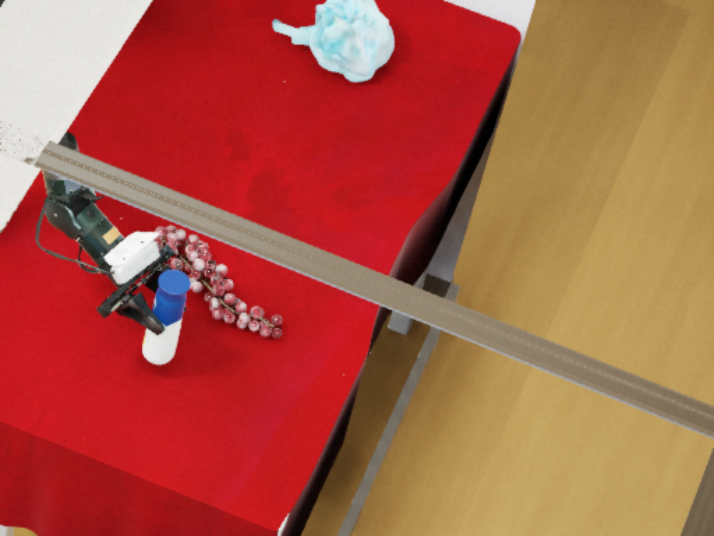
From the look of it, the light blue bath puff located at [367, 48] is 15.8 feet from the camera.
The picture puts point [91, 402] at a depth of 14.1 feet.
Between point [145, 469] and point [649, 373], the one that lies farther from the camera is point [649, 373].
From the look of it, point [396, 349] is 18.0 feet from the camera.
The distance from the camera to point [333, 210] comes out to 15.3 feet.
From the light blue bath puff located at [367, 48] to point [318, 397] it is 2.3 feet.
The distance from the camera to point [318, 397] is 14.4 feet.
